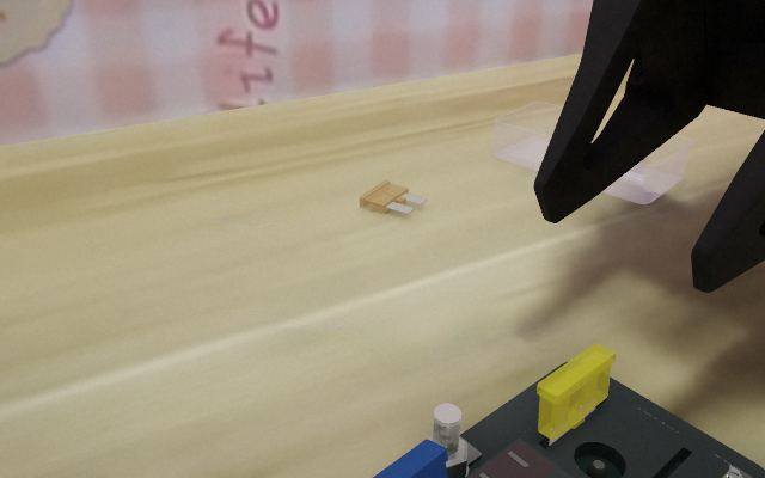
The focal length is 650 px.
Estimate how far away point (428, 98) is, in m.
0.35
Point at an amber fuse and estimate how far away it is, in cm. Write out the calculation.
Location: (379, 200)
Endpoints: (361, 195), (426, 198)
Size in pixels = √((426 - 361)² + (198 - 195)²) = 65 px
Physical size ≈ 2.4 cm
Distance = focal length × physical size / size in pixels = 650 × 2.4 / 65 = 24.0 cm
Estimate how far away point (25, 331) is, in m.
0.17
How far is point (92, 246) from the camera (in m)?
0.21
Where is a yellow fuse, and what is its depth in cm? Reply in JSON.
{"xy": [570, 398], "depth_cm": 11.3}
